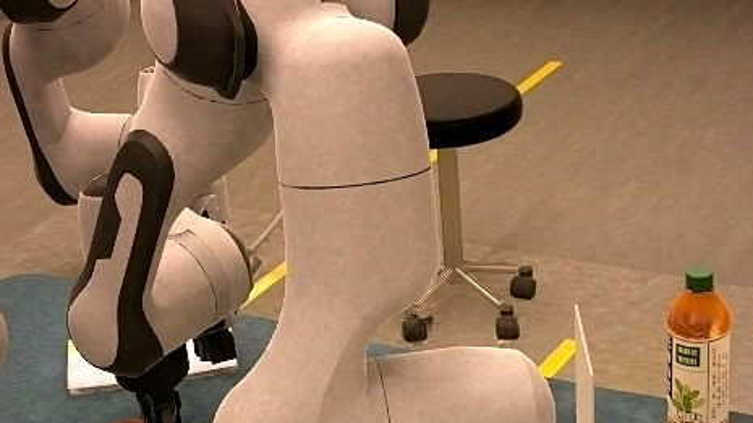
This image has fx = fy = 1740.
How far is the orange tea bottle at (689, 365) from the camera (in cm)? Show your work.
True size ≈ 6.5 cm
Edges: (667, 365), (728, 365)
Size in the image = 728 - 667 = 61 px
Distance from the camera = focal length · true size / size in the image = 1740 · 6.5 / 61 = 185.4 cm
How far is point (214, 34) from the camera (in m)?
1.21
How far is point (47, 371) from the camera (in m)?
2.17
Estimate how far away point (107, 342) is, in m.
1.52
